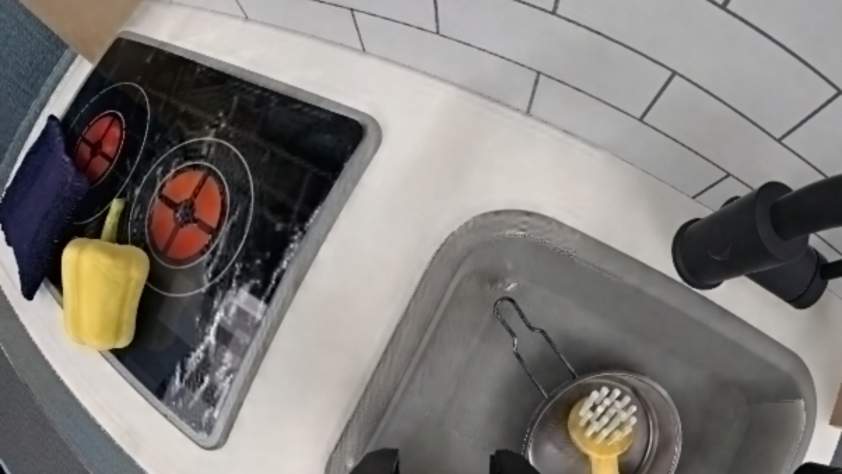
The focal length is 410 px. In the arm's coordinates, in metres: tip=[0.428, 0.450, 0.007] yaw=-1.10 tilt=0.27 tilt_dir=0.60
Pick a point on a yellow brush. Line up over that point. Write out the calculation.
Yellow brush: pixel (592, 427)
Going straight down, the gripper lands at: (451, 421)
Offset right in the picture ≈ 0.077 m
Offset up in the picture ≈ 0.001 m
Picture right, in the arm's axes = (cos(yaw), sin(yaw)) = (cos(-1.10), sin(-1.10)) = (0.454, -0.891)
Picture up, in the arm's axes = (-sin(yaw), cos(yaw)) = (0.891, 0.454)
Move = offset right · picture right + offset up · picture up = 0.077 · (0.454, -0.891) + 0.001 · (0.891, 0.454) = (0.036, -0.068) m
New position = tip + move = (0.428, 0.450) + (0.036, -0.068) = (0.464, 0.382) m
Distance to move = √(0.036² + (-0.068)²) = 0.077 m
Lined up before moving (within 0.02 m)? 0.077 ≥ 0.02, so no
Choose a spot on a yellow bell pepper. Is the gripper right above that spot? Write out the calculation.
Yellow bell pepper: pixel (93, 277)
Going straight down, the gripper lands at: (451, 421)
Offset right in the picture ≈ -0.167 m
Offset up in the picture ≈ 0.069 m
Picture right, in the arm's axes = (cos(yaw), sin(yaw)) = (cos(-1.10), sin(-1.10)) = (0.454, -0.891)
Picture up, in the arm's axes = (-sin(yaw), cos(yaw)) = (0.891, 0.454)
Move = offset right · picture right + offset up · picture up = -0.167 · (0.454, -0.891) + 0.069 · (0.891, 0.454) = (-0.014, 0.180) m
New position = tip + move = (0.428, 0.450) + (-0.014, 0.180) = (0.414, 0.630) m
Distance to move = √((-0.014)² + 0.180²) = 0.181 m
Lined up (within 0.02 m)? 0.181 ≥ 0.02, so no
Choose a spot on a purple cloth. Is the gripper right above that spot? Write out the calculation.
Purple cloth: pixel (48, 178)
Going straight down, the gripper lands at: (451, 421)
Offset right in the picture ≈ -0.279 m
Offset up in the picture ≈ 0.140 m
Picture right, in the arm's axes = (cos(yaw), sin(yaw)) = (cos(-1.10), sin(-1.10)) = (0.454, -0.891)
Picture up, in the arm's axes = (-sin(yaw), cos(yaw)) = (0.891, 0.454)
Move = offset right · picture right + offset up · picture up = -0.279 · (0.454, -0.891) + 0.140 · (0.891, 0.454) = (-0.002, 0.312) m
New position = tip + move = (0.428, 0.450) + (-0.002, 0.312) = (0.426, 0.762) m
Distance to move = √((-0.002)² + 0.312²) = 0.312 m
Lined up (within 0.02 m)? 0.312 ≥ 0.02, so no
